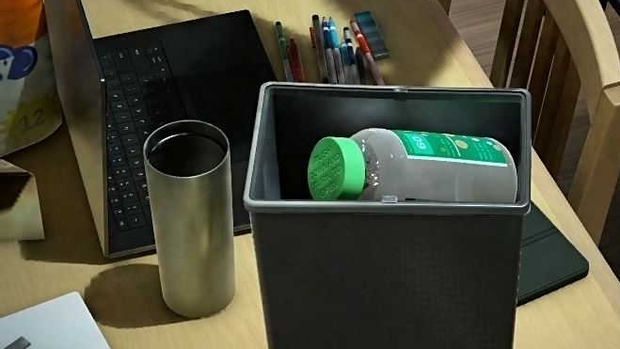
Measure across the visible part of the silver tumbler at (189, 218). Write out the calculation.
True size ≈ 7.5 cm
Edges: (152, 220), (232, 216)
Size in the image = √((232 − 152)² + (220 − 216)²) = 80 px
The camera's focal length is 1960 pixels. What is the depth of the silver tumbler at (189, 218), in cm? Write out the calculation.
Distance = focal length × true size ÷ size in the image = 1960 × 7.5 ÷ 80 = 183.8 cm
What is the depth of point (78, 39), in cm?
191.8
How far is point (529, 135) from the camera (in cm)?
155.3
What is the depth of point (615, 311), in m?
1.90
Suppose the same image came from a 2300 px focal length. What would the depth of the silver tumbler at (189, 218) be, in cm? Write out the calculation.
Distance = focal length × true size ÷ size in the image = 2300 × 7.5 ÷ 80 = 215.6 cm
